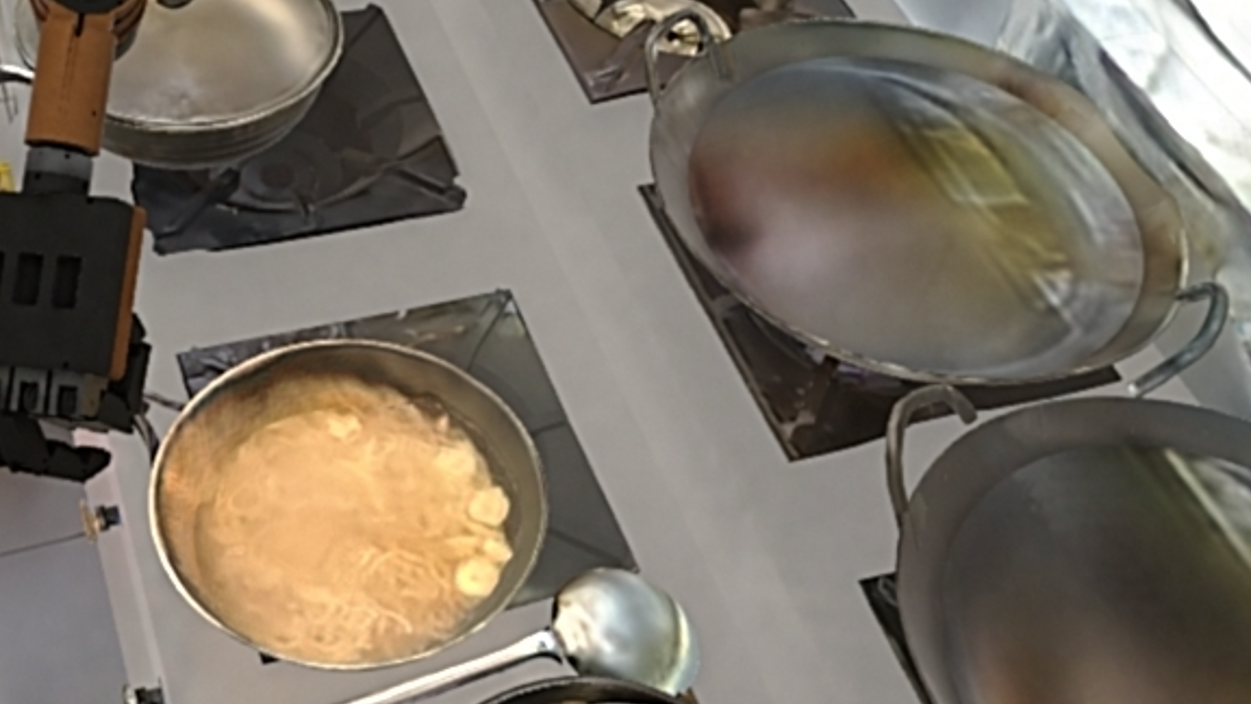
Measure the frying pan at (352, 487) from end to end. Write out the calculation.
True size ≈ 28.3 cm
Edges: (156, 544), (540, 467)
Size in the image = √((540 − 156)² + (544 − 467)²) = 392 px
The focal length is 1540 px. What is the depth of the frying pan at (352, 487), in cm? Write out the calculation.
Distance from the camera = focal length × true size / size in the image = 1540 × 28.3 / 392 = 111.2 cm
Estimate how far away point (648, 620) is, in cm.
113.5
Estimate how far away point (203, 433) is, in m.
1.16
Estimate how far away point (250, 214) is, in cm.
141.2
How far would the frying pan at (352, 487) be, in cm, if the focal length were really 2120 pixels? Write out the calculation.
Distance from the camera = focal length × true size / size in the image = 2120 × 28.3 / 392 = 153.1 cm
